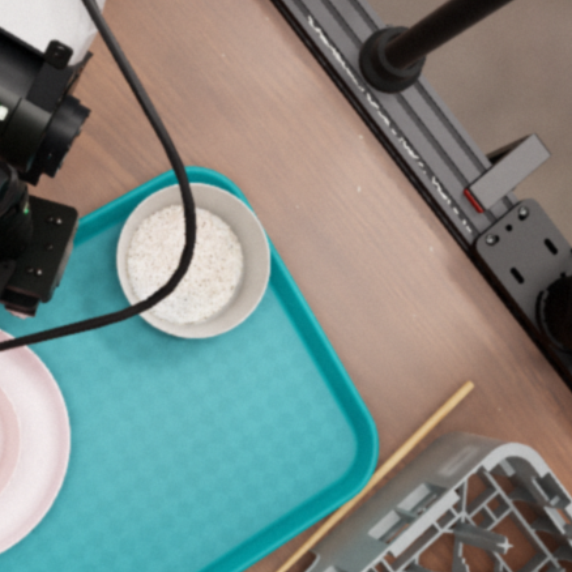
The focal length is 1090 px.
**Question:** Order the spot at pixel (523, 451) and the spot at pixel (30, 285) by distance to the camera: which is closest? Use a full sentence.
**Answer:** The spot at pixel (523, 451) and the spot at pixel (30, 285) differ in depth, and the closer of them is the spot at pixel (30, 285).

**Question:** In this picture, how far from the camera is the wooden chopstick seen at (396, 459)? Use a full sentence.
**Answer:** The distance from the camera to the wooden chopstick seen at (396, 459) is 0.905 meters.

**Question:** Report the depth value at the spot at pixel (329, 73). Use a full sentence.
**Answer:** From the lens, the spot at pixel (329, 73) is about 0.922 meters away.

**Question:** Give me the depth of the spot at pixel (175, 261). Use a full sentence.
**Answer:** In this image, the depth of the spot at pixel (175, 261) is roughly 0.856 meters.

